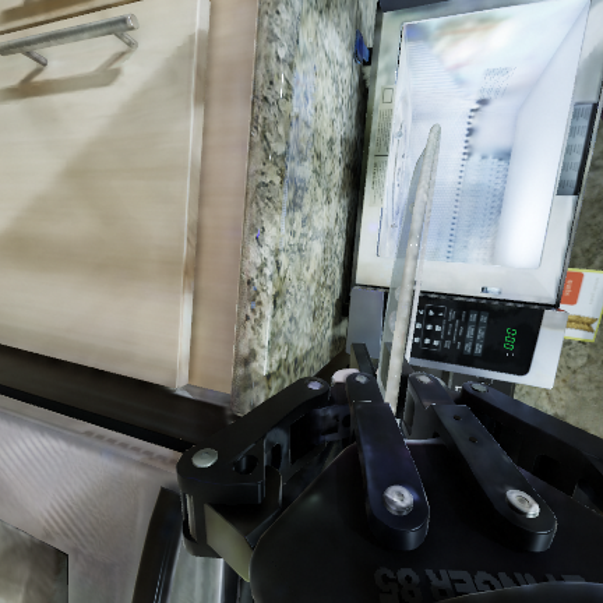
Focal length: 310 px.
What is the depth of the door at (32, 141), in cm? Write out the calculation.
Actual size: about 37.7 cm
Edges: (20, 348), (39, 26)
Size in pixels = sqrt((39 - 20)^2 + (348 - 26)^2) = 323 px
Distance from the camera = focal length * actual size / size in pixels = 310 * 37.7 / 323 = 36.2 cm
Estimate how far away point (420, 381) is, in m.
0.119
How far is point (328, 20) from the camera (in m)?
0.317
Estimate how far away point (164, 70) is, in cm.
31.6
